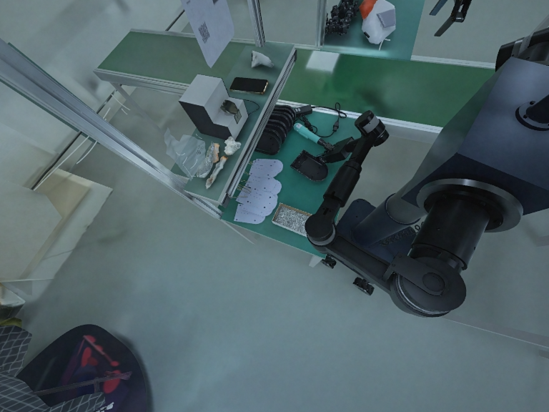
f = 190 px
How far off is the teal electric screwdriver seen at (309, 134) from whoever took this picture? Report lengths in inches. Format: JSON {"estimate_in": 41.2}
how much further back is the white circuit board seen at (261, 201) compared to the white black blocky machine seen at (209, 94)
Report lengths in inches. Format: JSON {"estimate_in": 15.1}
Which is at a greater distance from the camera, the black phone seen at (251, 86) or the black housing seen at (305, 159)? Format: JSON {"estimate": "black housing"}
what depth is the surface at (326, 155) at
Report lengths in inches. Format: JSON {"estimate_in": 33.0}
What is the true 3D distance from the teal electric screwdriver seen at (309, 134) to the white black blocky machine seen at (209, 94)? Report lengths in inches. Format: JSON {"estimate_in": 23.8}
